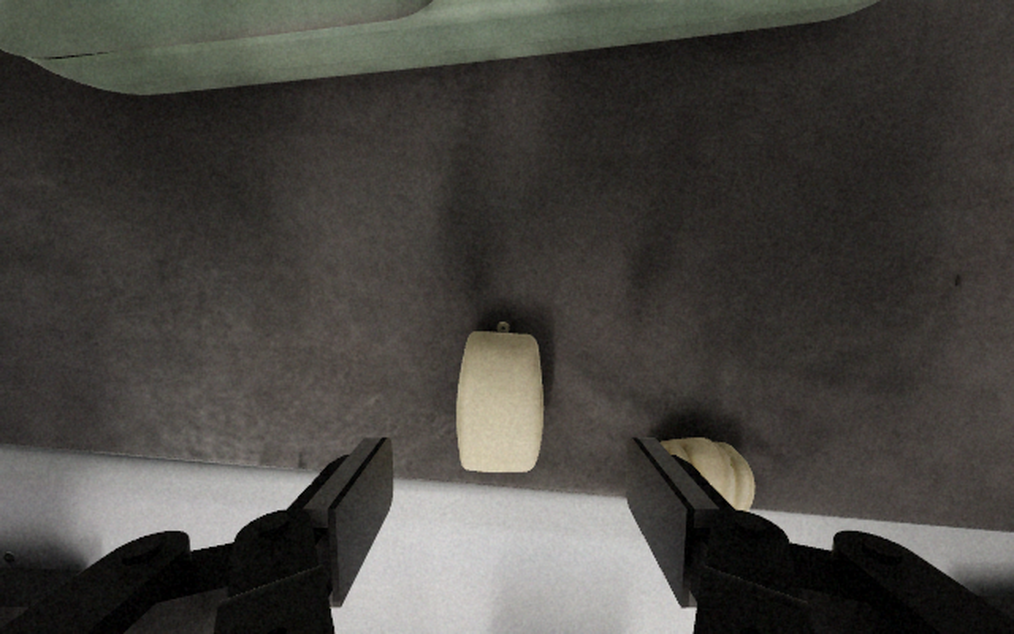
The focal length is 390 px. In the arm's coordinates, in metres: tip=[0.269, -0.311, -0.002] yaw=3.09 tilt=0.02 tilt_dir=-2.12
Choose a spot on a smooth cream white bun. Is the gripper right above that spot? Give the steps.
Smooth cream white bun: at (498, 378)
Where the gripper would land: (508, 419)
Gap right in the picture ~ -0.004 m
Gap up in the picture ~ 0.016 m
Picture right, in the arm's axes = (cos(yaw), sin(yaw)) = (cos(3.09), sin(3.09)) = (-0.999, 0.052)
Picture up, in the arm's axes = (-sin(yaw), cos(yaw)) = (-0.052, -0.999)
Move = gap right * picture right + gap up * picture up = -0.004 * (-0.999, 0.052) + 0.016 * (-0.052, -0.999) = (0.003, -0.016) m
Goal = tip + move = (0.269, -0.311) + (0.003, -0.016) = (0.272, -0.327) m
Length of the move = sqrt(0.003**2 + (-0.016)**2) = 0.016 m
Lined up (within 0.02 m)? 0.016 < 0.02, so yes
